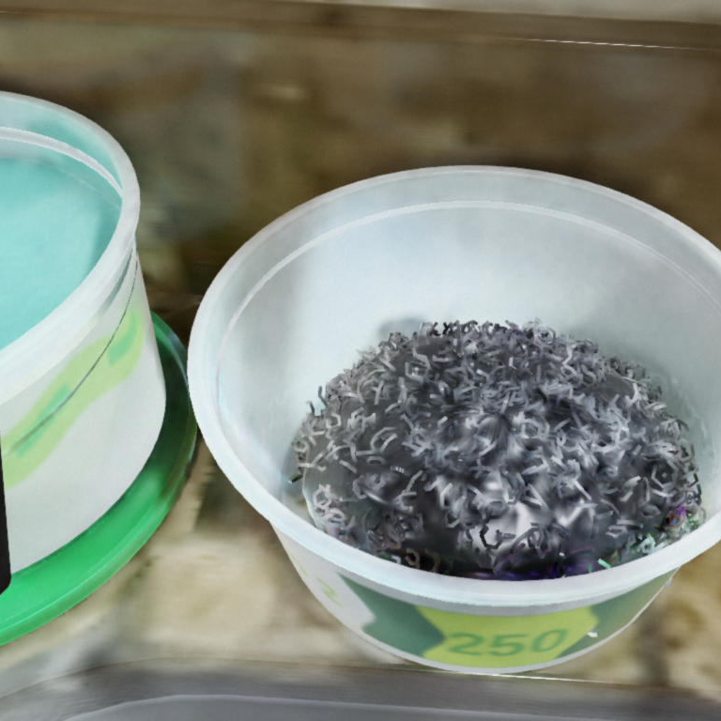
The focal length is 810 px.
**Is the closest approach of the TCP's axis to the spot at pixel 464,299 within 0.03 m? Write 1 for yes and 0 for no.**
1

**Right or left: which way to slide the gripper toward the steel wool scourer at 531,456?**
right

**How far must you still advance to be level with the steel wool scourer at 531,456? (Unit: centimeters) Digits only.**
5.7

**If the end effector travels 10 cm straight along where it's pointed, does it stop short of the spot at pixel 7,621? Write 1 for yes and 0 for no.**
0

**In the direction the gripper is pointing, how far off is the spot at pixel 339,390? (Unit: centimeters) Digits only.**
8.0

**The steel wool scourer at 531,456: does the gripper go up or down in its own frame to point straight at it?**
down

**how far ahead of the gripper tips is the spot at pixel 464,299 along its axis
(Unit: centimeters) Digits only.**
12.9

